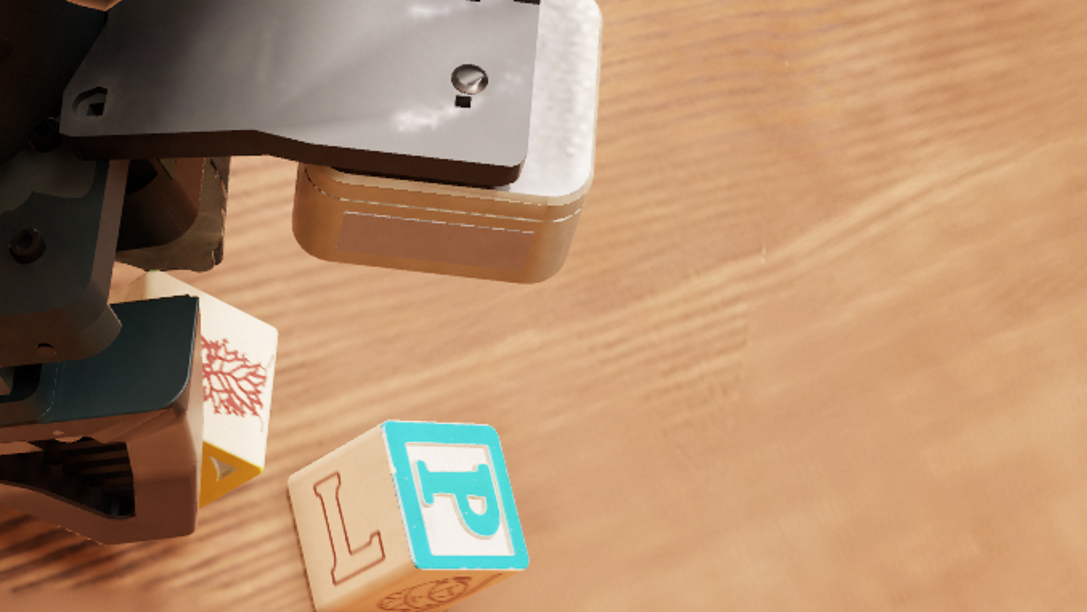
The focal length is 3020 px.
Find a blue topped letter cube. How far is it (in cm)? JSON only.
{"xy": [443, 534], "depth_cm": 56.5}
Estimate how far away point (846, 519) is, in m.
0.689
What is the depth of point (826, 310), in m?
0.714
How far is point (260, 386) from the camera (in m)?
0.549
